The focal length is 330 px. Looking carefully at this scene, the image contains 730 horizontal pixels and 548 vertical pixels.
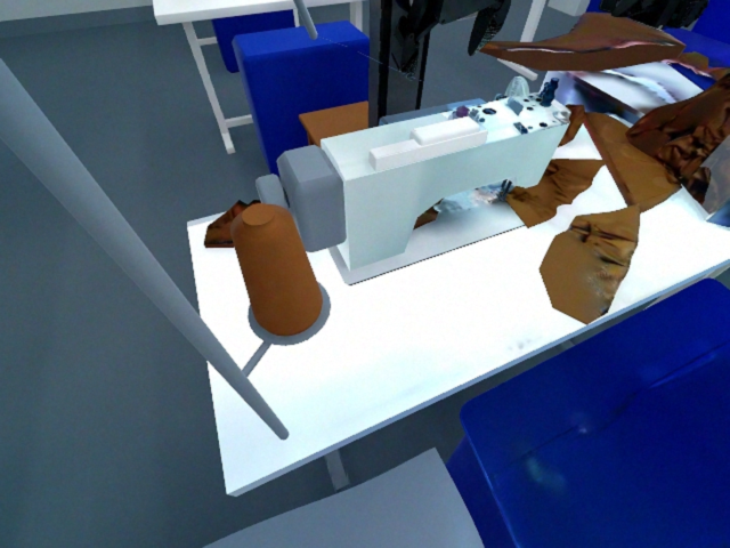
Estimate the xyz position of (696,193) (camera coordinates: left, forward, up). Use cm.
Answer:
(-71.2, 71.2, 17.3)

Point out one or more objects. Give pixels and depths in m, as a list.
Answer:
- thread cone (282, 254): 0.232 m
- sewing machine (414, 154): 0.471 m
- flat brown fabric panel (621, 153): 0.837 m

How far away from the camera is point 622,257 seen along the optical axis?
620 millimetres

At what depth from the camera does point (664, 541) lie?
45.2 cm

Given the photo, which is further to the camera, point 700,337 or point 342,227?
point 700,337

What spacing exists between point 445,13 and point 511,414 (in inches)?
22.72

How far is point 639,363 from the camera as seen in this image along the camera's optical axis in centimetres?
60.8

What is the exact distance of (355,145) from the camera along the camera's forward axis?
1.614 ft

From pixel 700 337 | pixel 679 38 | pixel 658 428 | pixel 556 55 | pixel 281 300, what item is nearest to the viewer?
pixel 281 300

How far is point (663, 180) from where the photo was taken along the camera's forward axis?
2.522 feet

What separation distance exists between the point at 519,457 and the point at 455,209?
475 millimetres

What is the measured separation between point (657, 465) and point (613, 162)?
672 millimetres

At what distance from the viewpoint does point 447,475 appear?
1.864 feet

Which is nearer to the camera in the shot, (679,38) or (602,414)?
(602,414)

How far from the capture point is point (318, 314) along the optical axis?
0.308 meters

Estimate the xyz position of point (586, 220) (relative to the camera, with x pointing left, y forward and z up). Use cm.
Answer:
(-46.4, 69.2, 11.1)

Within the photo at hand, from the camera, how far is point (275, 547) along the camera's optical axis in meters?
0.507

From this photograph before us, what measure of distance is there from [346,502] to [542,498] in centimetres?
30.1
